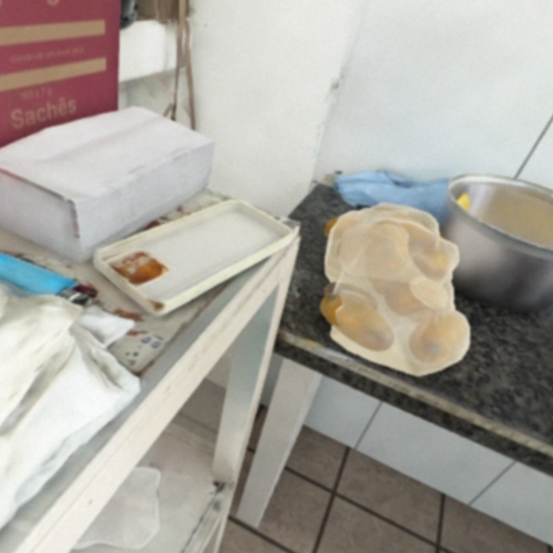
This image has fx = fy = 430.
For this image, is the camera closer to the shallow rectangular tray near 226,241 or not, when compared with the blue lighter near 8,268?
No

For this image, is the camera closer to the spot at 326,219 or not, when compared with the spot at 67,218?
No

For this image, is the camera closer to the spot at 313,48 or not, when compared with the spot at 161,131?
No

For this image, is the camera closer to the spot at 230,174 or not, when compared with the spot at 427,381?
No

How far from the camera would you say the spot at 42,406 is? Answer in a sentence.
The z-distance from the camera to the spot at 42,406 is 218 mm.

How far are the blue lighter near 8,268 and the shallow rectangular tray near 226,241 from each other? Answer in a sentence.
The 3D distance between the blue lighter near 8,268 and the shallow rectangular tray near 226,241 comes to 180 mm.

